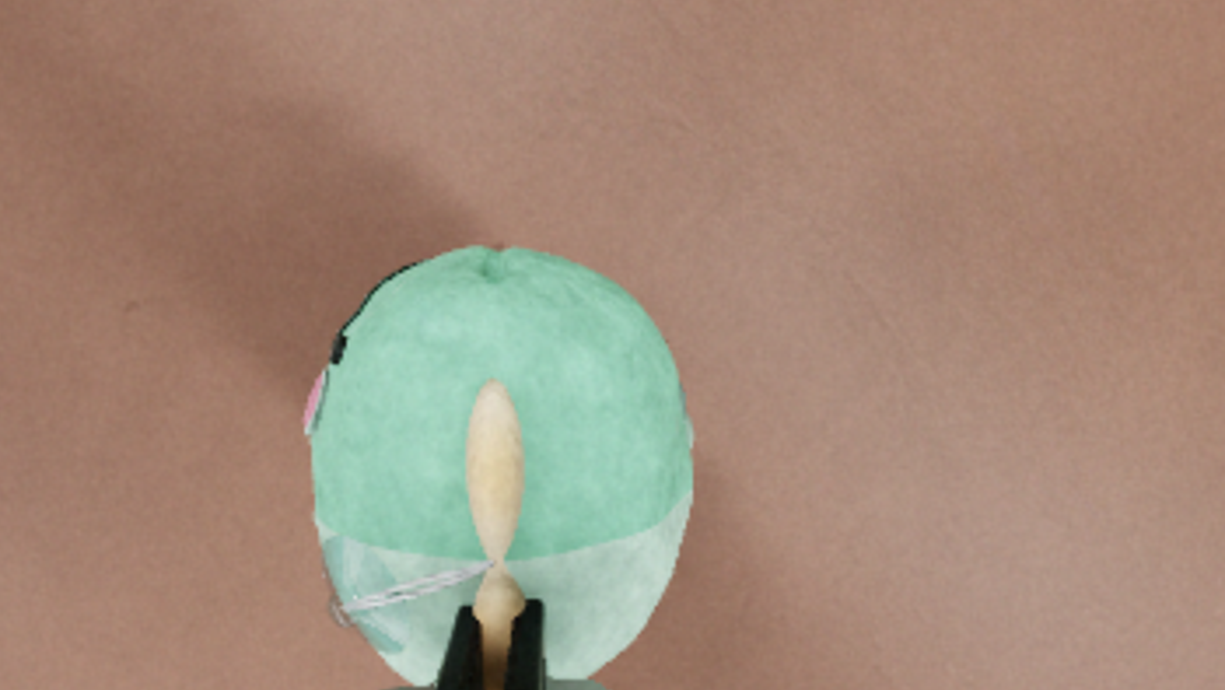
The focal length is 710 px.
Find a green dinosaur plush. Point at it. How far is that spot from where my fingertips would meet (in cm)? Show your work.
Where the fingertips would meet: at (502, 649), depth ≈ 15.7 cm
Green dinosaur plush: at (533, 457), depth ≈ 15.1 cm
Ahead = object depth - fingertip depth = 15.1 - 15.7 = -0.6 cm
Right of the fingertips ≈ 0.7 cm
Down from the fingertips ≈ -4.2 cm
Distance = √(ahead² + right² + down²) = √((-0.6)² + 0.7² + (-4.2)²) = 4.3 cm
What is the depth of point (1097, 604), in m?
0.349
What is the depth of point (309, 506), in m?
0.341
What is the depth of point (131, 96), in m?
0.320
